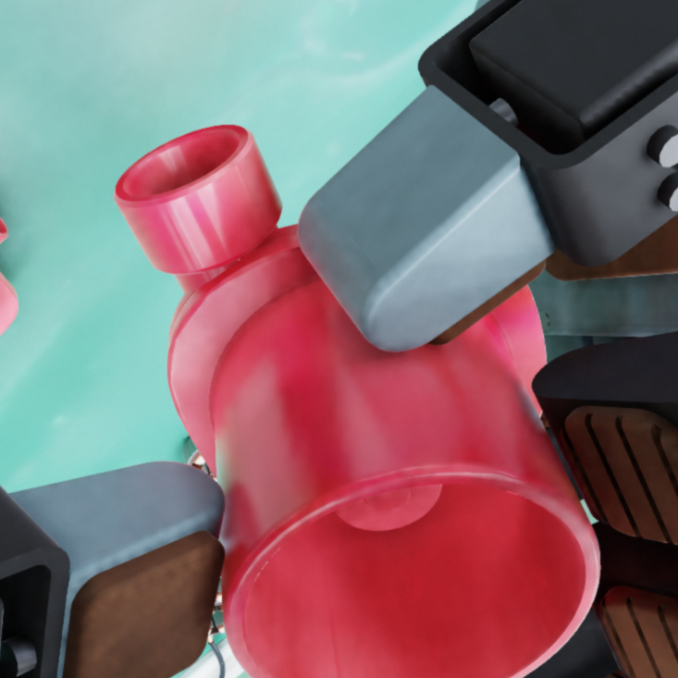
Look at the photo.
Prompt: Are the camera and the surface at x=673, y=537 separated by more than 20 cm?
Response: no

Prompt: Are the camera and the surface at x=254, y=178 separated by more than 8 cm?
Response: yes

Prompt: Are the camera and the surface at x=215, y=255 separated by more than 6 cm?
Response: yes

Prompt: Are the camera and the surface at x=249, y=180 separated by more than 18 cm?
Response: no

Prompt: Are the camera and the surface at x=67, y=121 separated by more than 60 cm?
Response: no

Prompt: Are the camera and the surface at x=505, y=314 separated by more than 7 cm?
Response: yes

